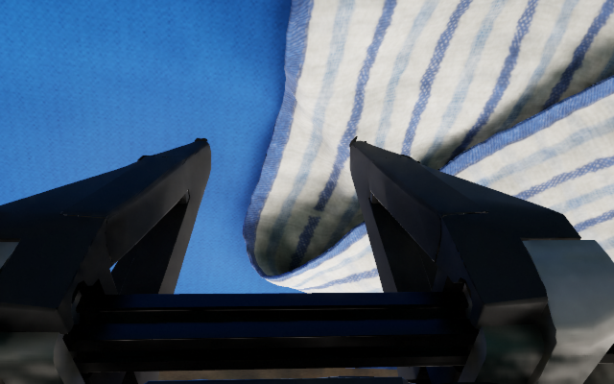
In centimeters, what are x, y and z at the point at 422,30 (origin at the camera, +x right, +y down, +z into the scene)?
(3.7, -5.1, 15.4)

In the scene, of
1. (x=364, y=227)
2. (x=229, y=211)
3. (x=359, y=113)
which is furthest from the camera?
(x=229, y=211)

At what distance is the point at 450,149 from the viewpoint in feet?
0.63

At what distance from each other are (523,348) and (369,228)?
0.231 feet

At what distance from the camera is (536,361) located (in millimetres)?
83

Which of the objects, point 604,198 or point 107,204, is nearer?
point 107,204

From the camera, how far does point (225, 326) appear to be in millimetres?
85

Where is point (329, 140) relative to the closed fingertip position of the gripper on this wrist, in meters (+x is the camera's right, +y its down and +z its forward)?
(0.017, -0.008, 0.014)

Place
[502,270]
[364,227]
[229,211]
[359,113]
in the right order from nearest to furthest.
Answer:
[502,270]
[359,113]
[364,227]
[229,211]

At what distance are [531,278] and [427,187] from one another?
1.35 inches

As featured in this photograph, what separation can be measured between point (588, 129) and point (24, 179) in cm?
21.8

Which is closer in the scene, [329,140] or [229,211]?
[329,140]

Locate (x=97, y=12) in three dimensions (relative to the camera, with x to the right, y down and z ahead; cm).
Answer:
(-6.9, -5.8, 15.9)

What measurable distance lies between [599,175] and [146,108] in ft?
0.56

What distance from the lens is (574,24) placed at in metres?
0.17

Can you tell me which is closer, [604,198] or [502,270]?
[502,270]

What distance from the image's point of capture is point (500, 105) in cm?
17.9

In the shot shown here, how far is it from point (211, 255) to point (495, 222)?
0.16 meters

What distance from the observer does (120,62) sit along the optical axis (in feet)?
0.56

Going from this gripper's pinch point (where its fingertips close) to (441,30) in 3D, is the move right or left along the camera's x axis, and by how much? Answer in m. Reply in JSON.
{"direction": "right", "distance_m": 0.053}

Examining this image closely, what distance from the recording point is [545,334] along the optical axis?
0.08m

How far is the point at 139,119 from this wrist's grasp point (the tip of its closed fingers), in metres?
0.06

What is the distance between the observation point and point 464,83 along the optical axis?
6.77 inches

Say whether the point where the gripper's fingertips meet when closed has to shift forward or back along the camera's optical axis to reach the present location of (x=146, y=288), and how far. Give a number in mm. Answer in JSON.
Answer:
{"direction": "back", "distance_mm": 38}

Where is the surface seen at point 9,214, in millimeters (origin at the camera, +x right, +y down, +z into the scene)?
(-55, 4, 90)

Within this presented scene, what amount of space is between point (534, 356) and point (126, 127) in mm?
158

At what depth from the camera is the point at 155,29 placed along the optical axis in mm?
163
